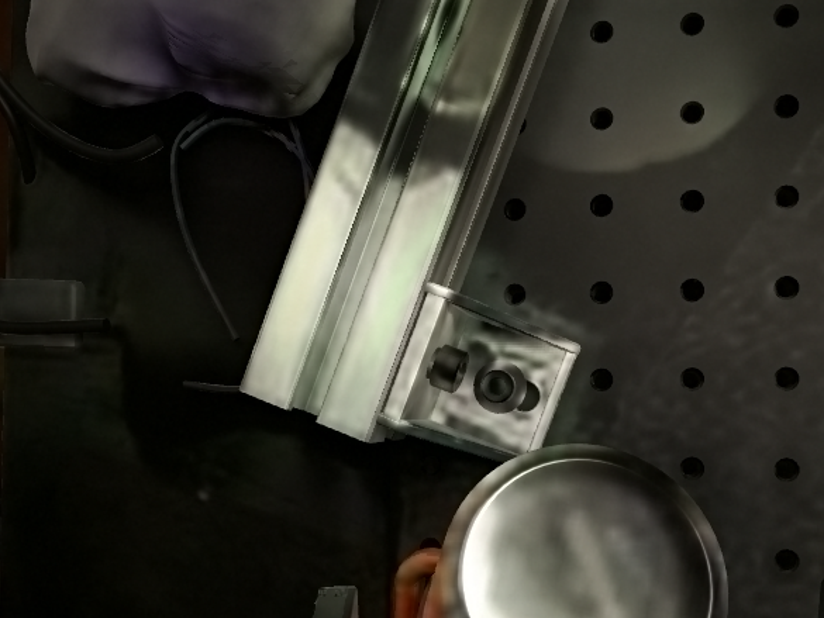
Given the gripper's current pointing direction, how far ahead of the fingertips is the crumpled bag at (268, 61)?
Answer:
Still 10.2 centimetres.
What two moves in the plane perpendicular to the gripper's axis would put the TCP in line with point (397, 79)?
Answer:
Shift 3.8 centimetres left and 11.0 centimetres up.
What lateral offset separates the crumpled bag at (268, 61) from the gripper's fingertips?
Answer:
7.6 centimetres left to line up with the crumpled bag at (268, 61).
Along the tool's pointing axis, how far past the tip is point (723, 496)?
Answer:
Point (723, 496): 6.7 centimetres.
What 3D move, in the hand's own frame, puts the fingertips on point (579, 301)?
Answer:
Measured from the fingertips in the gripper's frame, point (579, 301) lies 1.4 centimetres right, 5.1 centimetres up and 8.9 centimetres forward.
